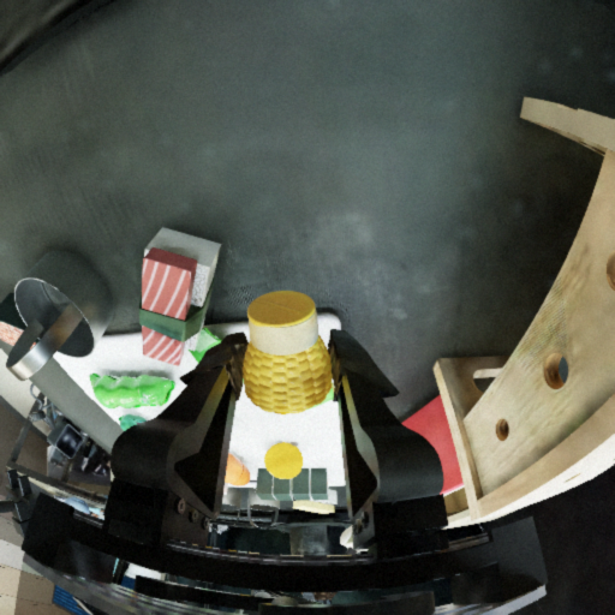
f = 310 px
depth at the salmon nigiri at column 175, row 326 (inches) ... 6.0
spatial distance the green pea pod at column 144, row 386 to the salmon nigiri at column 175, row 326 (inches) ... 3.7
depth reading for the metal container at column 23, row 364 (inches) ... 4.7
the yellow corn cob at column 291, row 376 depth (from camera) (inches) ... 4.4
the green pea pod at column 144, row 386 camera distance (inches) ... 8.2
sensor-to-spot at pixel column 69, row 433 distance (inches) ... 12.7
